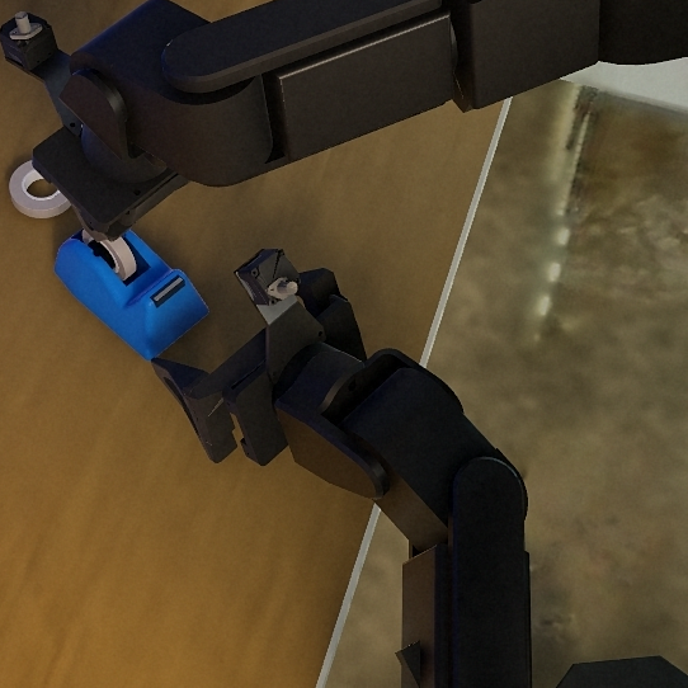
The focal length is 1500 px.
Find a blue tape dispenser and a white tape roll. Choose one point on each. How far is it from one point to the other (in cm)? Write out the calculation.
Blue tape dispenser: at (161, 310), depth ≈ 100.8 cm
White tape roll: at (48, 208), depth ≈ 108.5 cm
Gap in the image plane ≈ 11.4 cm
Depth gap = 108.5 - 100.8 = 7.7 cm
Total distance = sqrt(gap in the image plane^2 + depth gap^2) = sqrt(11.4^2 + 7.7^2) = 13.8 cm
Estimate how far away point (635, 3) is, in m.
0.814
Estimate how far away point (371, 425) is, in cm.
85.7
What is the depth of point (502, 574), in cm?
82.9
